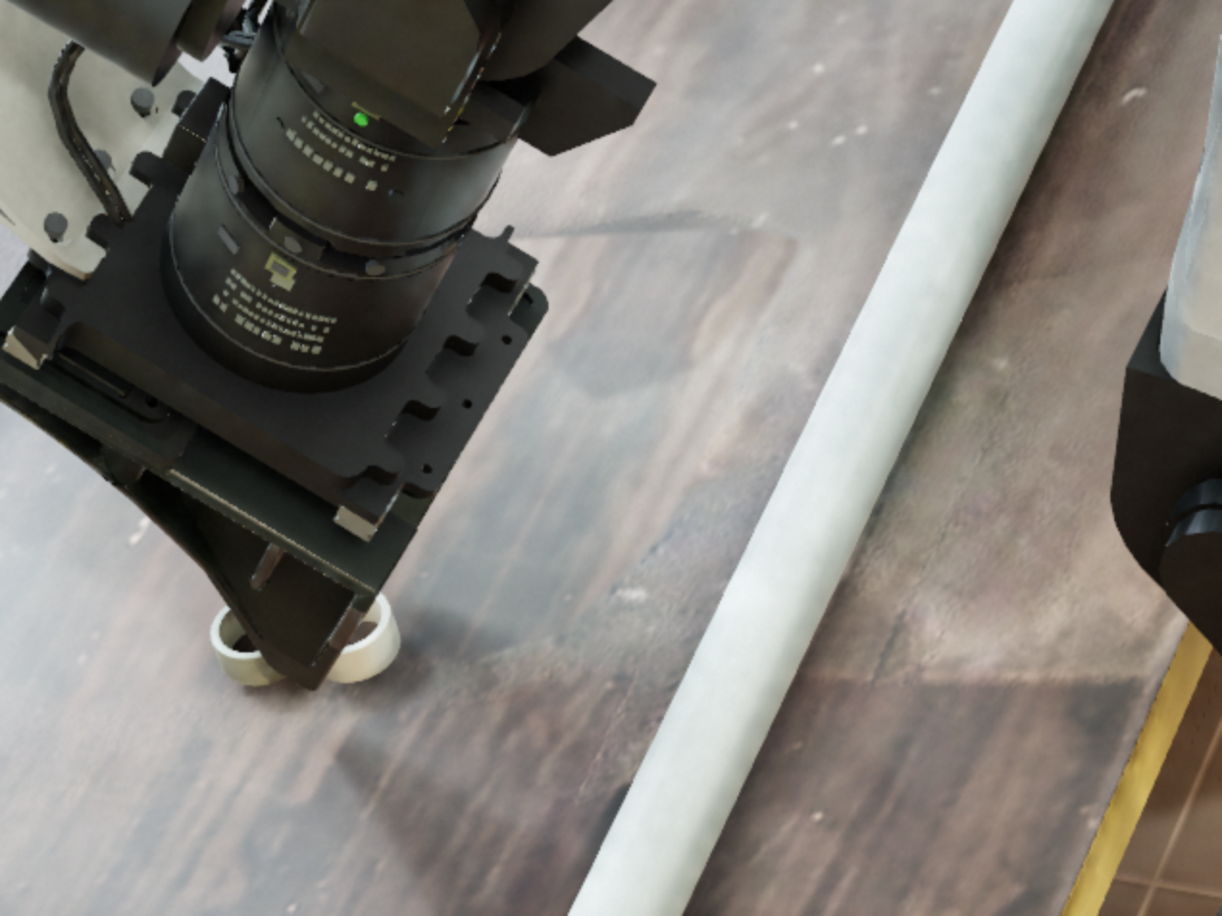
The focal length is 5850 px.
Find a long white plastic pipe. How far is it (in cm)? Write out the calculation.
Pixel: (707, 763)
Edge pixels: (802, 435), (886, 475)
Span in the image = sqrt((886 - 802)^2 + (475 - 435)^2) = 93 px
Physical span ≈ 2.1 cm
Distance = focal length * physical span / span in the image = 5850 * 2.1 / 93 = 132.1 cm
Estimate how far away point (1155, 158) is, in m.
1.39
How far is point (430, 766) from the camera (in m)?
1.30
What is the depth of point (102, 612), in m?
1.36
